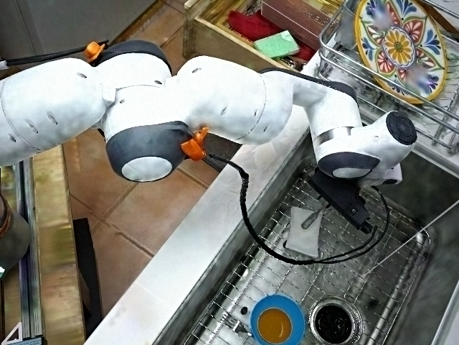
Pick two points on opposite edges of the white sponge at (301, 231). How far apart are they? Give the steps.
Real size ≈ 7.2 cm
Opposite edges: (289, 230), (319, 234)
Size in the image = √((319 − 289)² + (234 − 230)²) = 30 px
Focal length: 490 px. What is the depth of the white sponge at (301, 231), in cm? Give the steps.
Depth = focal length × real size / size in the image = 490 × 7.2 / 30 = 117.6 cm
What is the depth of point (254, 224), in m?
1.142
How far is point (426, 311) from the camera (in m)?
0.991
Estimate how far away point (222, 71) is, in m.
0.664
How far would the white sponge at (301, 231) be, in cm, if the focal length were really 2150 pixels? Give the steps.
Depth = focal length × real size / size in the image = 2150 × 7.2 / 30 = 516.0 cm
